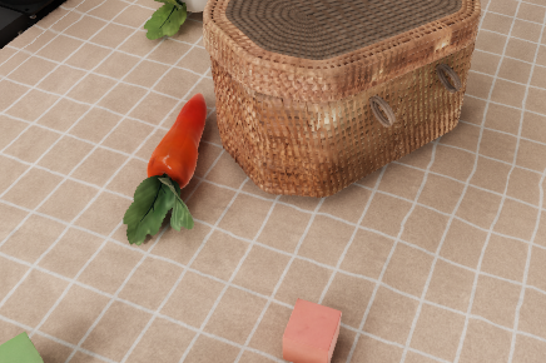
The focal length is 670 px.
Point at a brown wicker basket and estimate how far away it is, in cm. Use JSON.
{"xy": [317, 63], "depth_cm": 54.0}
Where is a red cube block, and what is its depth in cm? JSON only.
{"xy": [313, 331], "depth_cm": 49.5}
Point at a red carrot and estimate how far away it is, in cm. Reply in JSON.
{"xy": [159, 183], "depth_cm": 61.1}
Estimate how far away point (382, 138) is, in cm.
64.0
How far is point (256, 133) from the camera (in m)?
0.595
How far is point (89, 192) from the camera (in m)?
0.627
